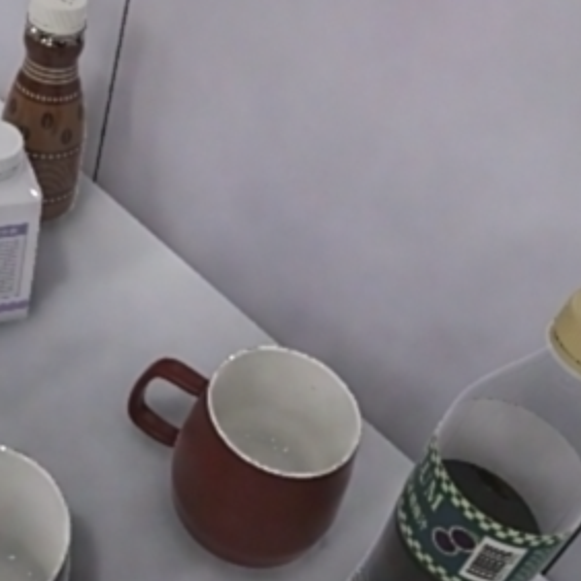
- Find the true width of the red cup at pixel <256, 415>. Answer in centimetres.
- 10.5 cm.
